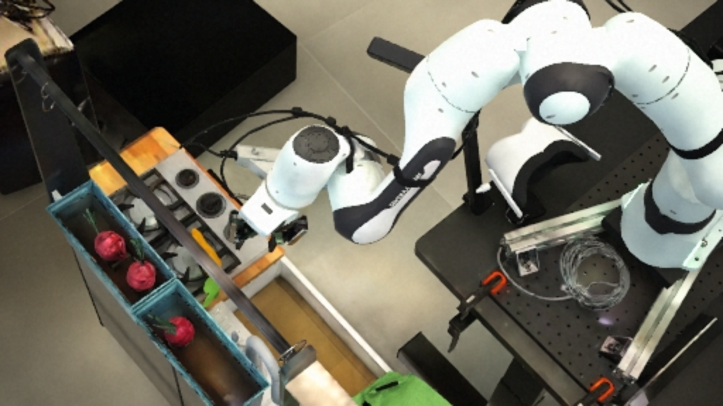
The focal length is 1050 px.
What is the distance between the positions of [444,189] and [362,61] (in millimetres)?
474

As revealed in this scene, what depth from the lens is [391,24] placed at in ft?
10.173

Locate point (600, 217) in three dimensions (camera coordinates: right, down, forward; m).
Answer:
(0.444, 0.027, 1.946)

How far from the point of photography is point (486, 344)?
8.622 feet

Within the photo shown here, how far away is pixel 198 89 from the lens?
2713mm

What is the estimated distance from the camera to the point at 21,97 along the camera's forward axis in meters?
1.744

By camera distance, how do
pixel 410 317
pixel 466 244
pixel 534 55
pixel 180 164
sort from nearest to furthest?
pixel 534 55
pixel 466 244
pixel 180 164
pixel 410 317

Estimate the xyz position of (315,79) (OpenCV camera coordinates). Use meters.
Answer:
(-0.131, -0.352, 2.986)

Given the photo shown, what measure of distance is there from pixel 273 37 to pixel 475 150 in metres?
1.090

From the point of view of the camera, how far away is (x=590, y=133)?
210.1cm

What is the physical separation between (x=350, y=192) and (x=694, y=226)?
595mm

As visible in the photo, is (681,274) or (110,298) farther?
(110,298)

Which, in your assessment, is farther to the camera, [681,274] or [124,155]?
[124,155]

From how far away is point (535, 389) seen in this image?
209.3 centimetres

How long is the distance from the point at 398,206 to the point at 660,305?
56.4cm

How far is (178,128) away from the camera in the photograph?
104.40 inches

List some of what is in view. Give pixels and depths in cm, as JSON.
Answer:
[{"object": "curved white panel", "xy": [524, 158], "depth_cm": 187.0}, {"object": "red radish", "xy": [144, 279], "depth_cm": 185.6}]

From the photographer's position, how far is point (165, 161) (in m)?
2.148
